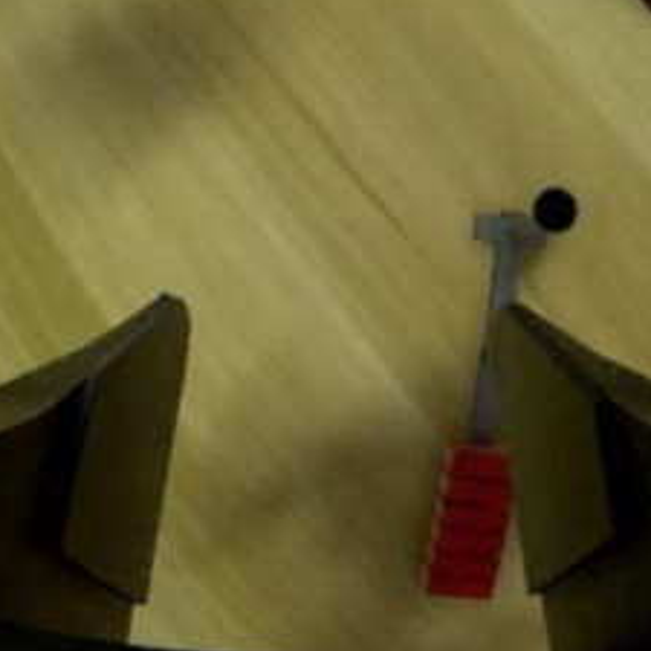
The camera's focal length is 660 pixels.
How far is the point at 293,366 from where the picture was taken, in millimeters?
261 millimeters
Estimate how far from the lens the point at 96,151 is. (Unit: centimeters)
26.3 centimeters
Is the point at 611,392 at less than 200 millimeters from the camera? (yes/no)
Yes
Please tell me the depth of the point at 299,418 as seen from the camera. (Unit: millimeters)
262 millimeters
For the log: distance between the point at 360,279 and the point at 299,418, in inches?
2.4 inches
